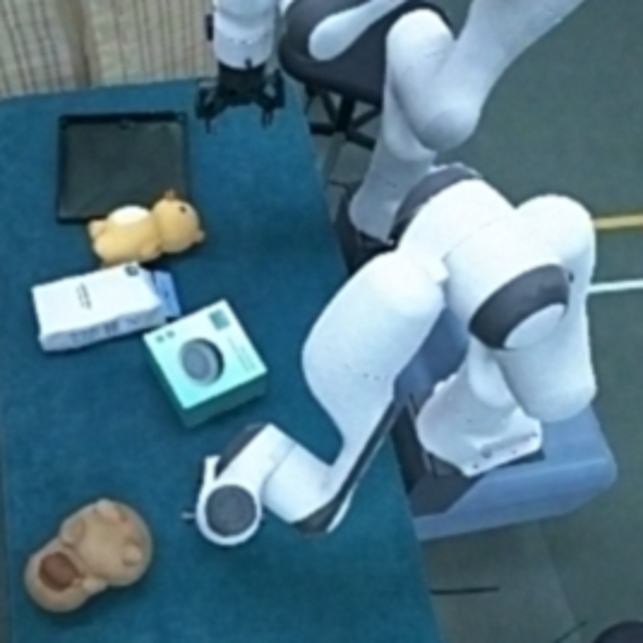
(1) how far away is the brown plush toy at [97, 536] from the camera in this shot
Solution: Estimated at 3.6 feet.
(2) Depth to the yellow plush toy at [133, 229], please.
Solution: The camera is 4.8 feet from the yellow plush toy at [133, 229].
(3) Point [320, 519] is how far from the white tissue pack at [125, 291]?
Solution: I'd say 2.1 feet.
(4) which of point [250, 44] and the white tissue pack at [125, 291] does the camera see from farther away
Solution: The farther one is the white tissue pack at [125, 291].
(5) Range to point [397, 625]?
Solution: Its depth is about 4.0 feet.
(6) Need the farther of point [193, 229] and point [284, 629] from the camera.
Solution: Point [193, 229], by depth.
